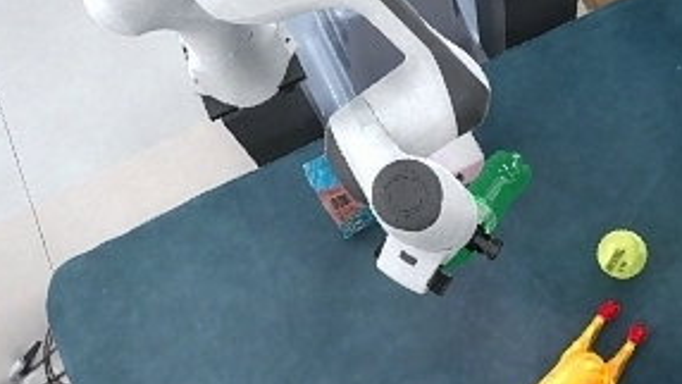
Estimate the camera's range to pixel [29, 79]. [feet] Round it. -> 8
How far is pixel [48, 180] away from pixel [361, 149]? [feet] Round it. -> 5
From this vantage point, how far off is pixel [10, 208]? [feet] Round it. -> 8
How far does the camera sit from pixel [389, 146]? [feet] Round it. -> 3
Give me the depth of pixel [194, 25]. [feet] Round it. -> 4
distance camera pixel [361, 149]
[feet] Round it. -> 3
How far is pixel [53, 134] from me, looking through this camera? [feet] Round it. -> 8
